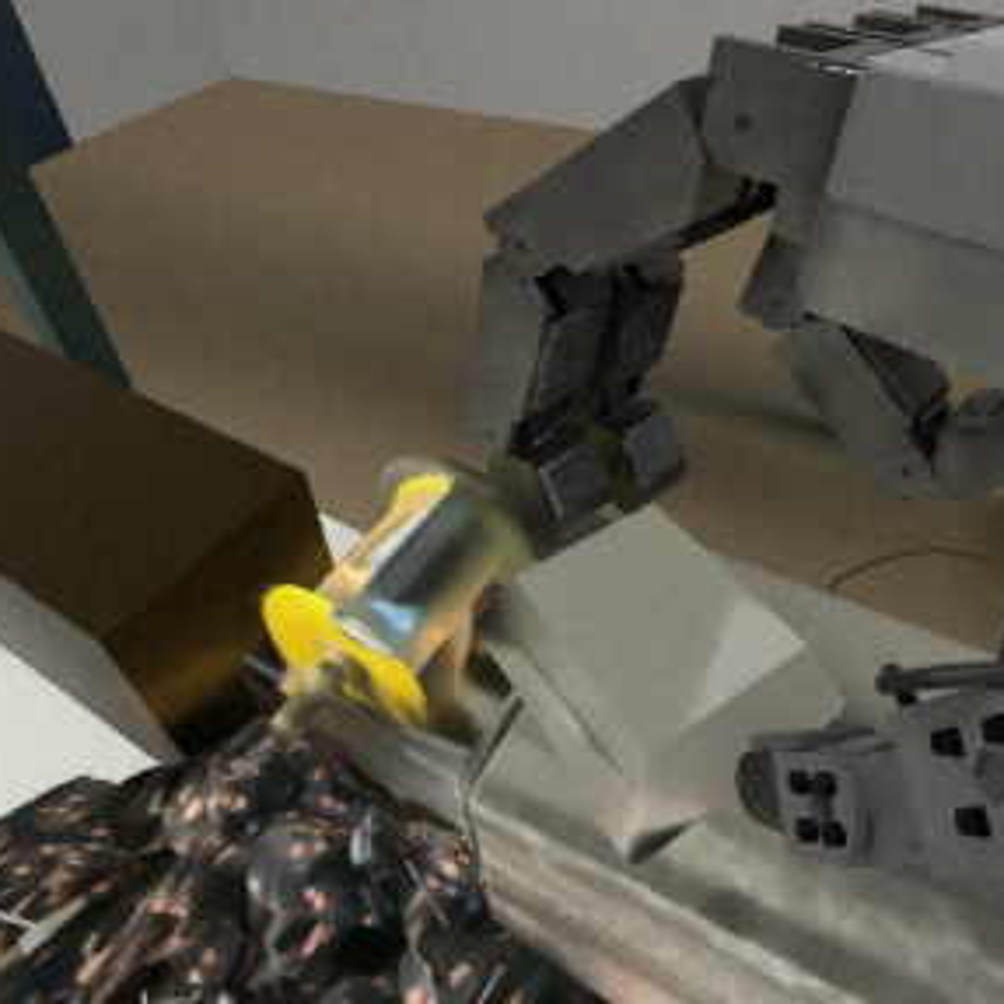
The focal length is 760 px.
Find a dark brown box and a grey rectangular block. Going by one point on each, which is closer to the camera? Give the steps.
Dark brown box: pixel (33, 547), depth ≈ 24.8 cm
Grey rectangular block: pixel (585, 648), depth ≈ 16.8 cm
Comparison: 16.8 < 24.8
Answer: grey rectangular block
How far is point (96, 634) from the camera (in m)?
0.223
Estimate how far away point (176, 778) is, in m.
0.257
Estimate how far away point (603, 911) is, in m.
0.197
